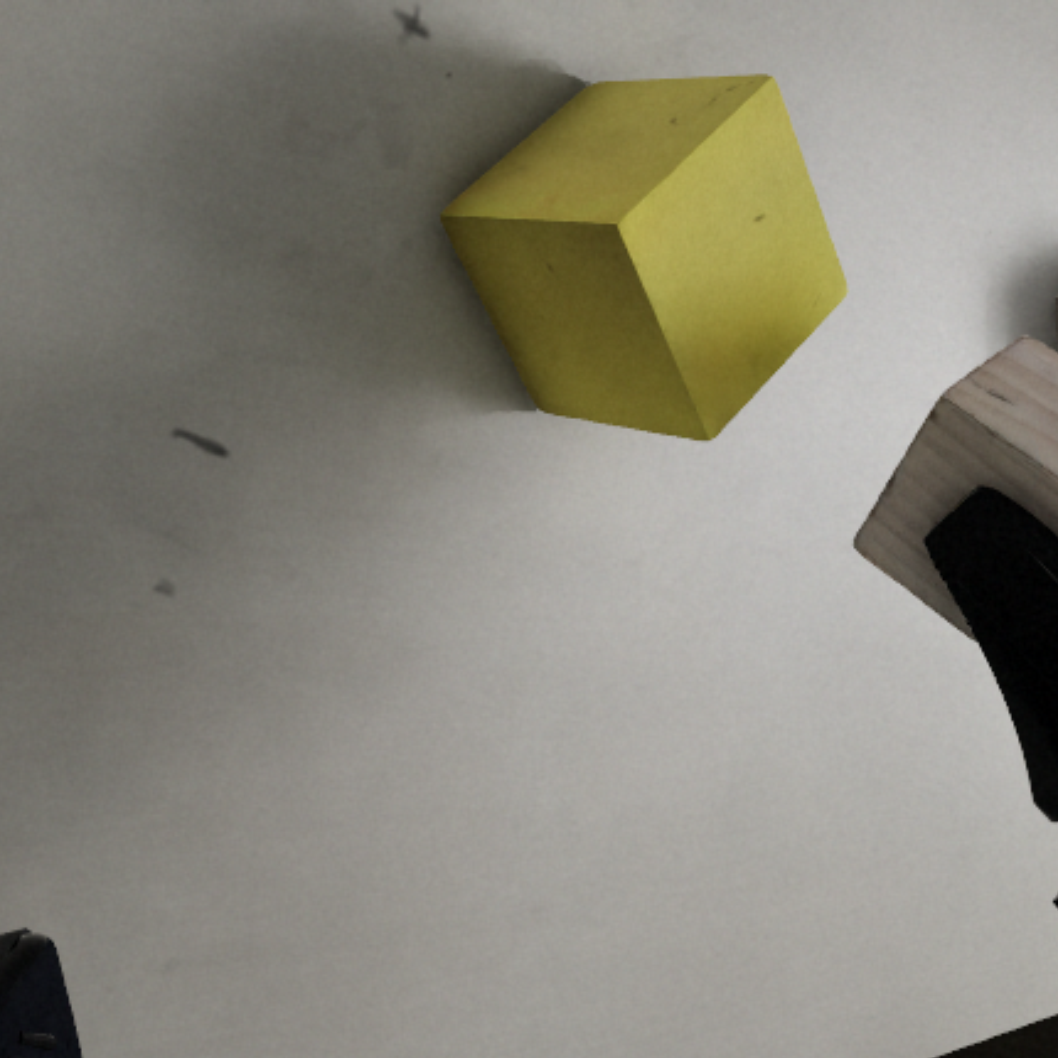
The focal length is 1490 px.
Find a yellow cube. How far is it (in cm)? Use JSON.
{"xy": [606, 262], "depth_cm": 32.2}
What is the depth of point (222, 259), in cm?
31.6
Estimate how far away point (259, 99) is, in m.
0.314
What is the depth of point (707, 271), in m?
0.333
